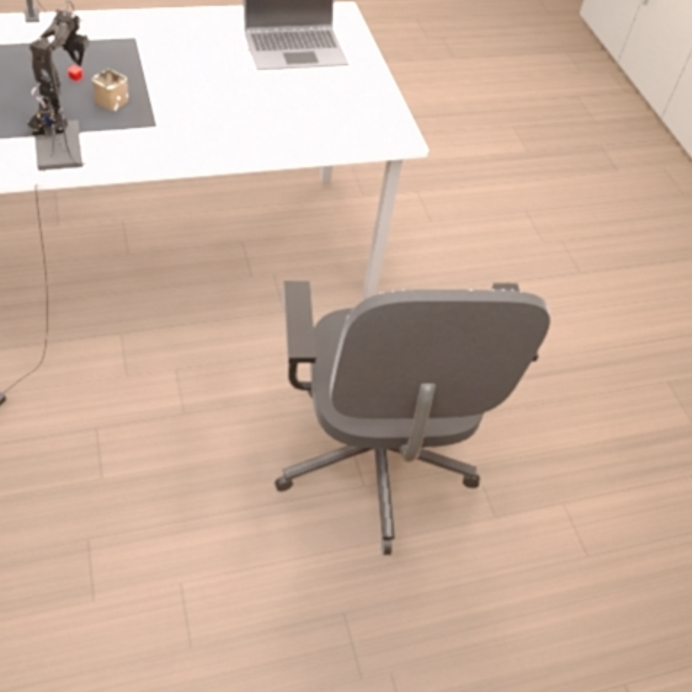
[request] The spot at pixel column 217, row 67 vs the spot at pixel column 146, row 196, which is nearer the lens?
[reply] The spot at pixel column 217, row 67
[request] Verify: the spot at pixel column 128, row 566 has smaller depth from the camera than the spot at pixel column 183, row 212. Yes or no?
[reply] Yes
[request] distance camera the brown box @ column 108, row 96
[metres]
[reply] 2.68 metres
